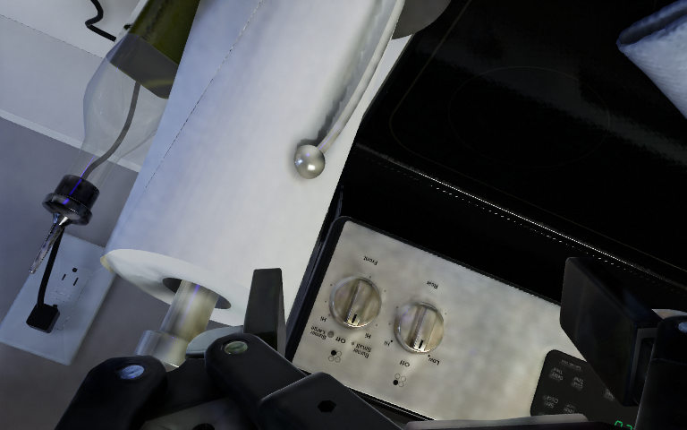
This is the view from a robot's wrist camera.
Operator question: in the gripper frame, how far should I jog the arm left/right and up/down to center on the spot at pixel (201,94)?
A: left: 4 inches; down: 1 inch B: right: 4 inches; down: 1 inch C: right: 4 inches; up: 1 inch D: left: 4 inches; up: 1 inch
D
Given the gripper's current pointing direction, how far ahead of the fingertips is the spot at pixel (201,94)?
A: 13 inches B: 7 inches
B
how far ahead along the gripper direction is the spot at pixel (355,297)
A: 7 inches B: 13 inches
B
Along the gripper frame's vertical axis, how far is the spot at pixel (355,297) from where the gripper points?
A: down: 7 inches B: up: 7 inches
A
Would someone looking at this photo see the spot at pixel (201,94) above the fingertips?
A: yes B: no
A
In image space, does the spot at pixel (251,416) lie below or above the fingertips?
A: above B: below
B
